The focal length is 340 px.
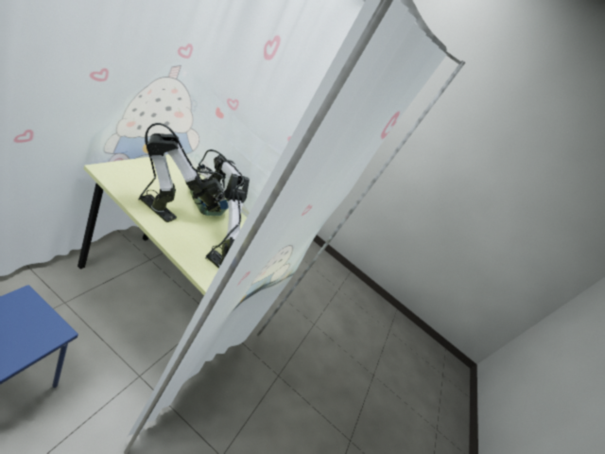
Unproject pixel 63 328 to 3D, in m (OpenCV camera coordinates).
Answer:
(-0.973, 0.414, 1.395)

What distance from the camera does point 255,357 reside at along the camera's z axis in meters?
2.274

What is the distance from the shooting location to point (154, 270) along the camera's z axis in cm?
237.7

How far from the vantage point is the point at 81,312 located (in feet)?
6.325

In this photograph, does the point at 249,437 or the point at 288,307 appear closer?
the point at 249,437

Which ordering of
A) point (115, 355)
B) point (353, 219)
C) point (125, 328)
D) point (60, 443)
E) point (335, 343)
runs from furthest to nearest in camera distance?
point (353, 219)
point (335, 343)
point (125, 328)
point (115, 355)
point (60, 443)

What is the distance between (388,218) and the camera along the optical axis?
3.252 metres

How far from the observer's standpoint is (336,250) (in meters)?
3.606

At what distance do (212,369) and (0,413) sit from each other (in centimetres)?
96.0

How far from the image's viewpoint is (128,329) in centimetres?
198.7

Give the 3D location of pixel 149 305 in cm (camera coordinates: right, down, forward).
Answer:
(-96.6, 49.9, 216.5)

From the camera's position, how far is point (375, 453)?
86.28 inches

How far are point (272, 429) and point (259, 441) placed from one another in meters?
0.106

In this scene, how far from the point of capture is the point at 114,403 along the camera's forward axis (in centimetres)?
168.8

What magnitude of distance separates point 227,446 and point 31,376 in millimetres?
1001

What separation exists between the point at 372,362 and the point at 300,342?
0.673 meters

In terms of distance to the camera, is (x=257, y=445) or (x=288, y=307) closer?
(x=257, y=445)
